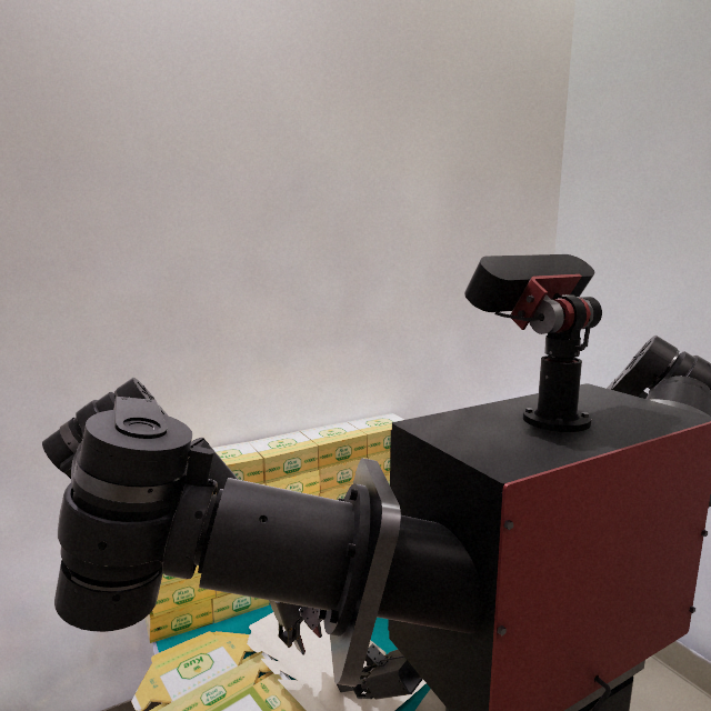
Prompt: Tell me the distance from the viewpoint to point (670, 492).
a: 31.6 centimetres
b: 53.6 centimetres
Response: b

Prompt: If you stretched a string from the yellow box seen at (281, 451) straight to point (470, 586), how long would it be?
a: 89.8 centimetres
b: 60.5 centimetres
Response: a

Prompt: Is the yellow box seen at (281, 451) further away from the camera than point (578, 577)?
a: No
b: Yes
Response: b

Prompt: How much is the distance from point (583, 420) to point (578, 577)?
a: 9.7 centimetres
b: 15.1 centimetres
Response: b

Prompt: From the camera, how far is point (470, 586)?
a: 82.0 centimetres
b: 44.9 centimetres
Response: b

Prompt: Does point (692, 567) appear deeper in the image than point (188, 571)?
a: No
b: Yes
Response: b

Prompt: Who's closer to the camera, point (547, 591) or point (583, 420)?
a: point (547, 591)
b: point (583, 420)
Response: a

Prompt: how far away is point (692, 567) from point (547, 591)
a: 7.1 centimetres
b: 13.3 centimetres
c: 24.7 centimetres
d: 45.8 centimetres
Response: c

